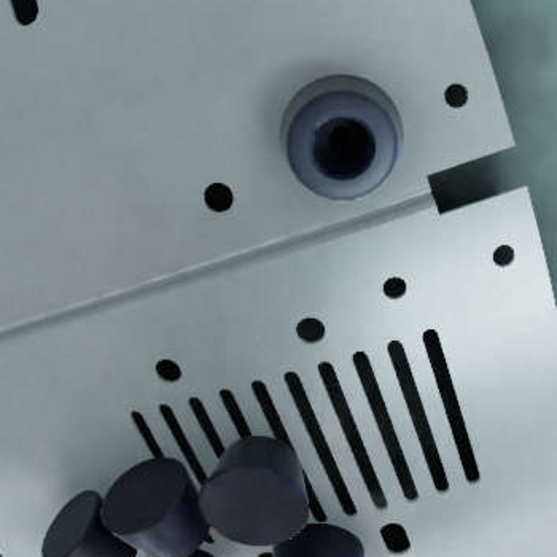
Query: What distance is point (215, 78) from the camera at in millimetres? Tell me briefly.
Result: About 85 mm from the camera.
Query: How much distance separates the camera from point (508, 77) in millimetres? Tell me briefly.
Result: It's roughly 89 mm from the lens.
Query: I need to know: is point (147, 10) over 40 mm from the camera? Answer yes or no.
Result: yes
Query: In this picture, how far from the camera is point (207, 54) in millimetres? Tell me briefly.
Result: Its depth is about 84 mm.
Query: Tell me how far into the scene point (81, 411) sits, measured from the camera. Use millimetres. Tell me briefly.
Result: 108 mm.
Query: Depth estimate for point (132, 191), please. Use millimetres. Tell me briefly.
Result: Around 92 mm.
